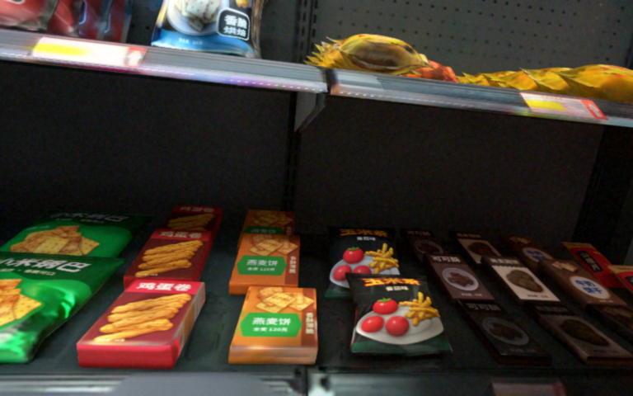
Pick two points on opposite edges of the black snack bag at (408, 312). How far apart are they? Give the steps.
Real size ≈ 11.0 cm
Edges: (355, 315), (437, 311)
Size in pixels = √((437 - 355)² + (315 - 311)²) = 82 px
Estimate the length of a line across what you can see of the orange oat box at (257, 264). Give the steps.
Real size ≈ 9.9 cm
Edges: (234, 263), (299, 266)
Size in pixels = √((299 - 234)² + (266 - 263)²) = 65 px
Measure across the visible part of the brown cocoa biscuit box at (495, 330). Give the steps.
Real size ≈ 12.7 cm
Edges: (463, 299), (531, 366)
Size in pixels = √((531 - 463)² + (366 - 299)²) = 95 px
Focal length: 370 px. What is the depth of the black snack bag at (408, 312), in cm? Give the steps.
Depth = focal length · real size / size in pixels = 370 · 11.0 / 82 = 49.6 cm
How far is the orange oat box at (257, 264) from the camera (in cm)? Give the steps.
Depth = focal length · real size / size in pixels = 370 · 9.9 / 65 = 56.4 cm
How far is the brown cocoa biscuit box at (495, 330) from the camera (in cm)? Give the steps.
Depth = focal length · real size / size in pixels = 370 · 12.7 / 95 = 49.5 cm
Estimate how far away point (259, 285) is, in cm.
53.3
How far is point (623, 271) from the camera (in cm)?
67.1
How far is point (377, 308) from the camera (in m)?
0.467
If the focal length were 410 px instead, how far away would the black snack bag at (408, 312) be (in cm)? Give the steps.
Depth = focal length · real size / size in pixels = 410 · 11.0 / 82 = 55.0 cm
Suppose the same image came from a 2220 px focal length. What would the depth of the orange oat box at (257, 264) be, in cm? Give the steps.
Depth = focal length · real size / size in pixels = 2220 · 9.9 / 65 = 338.1 cm
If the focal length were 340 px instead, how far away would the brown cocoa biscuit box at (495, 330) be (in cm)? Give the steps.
Depth = focal length · real size / size in pixels = 340 · 12.7 / 95 = 45.5 cm
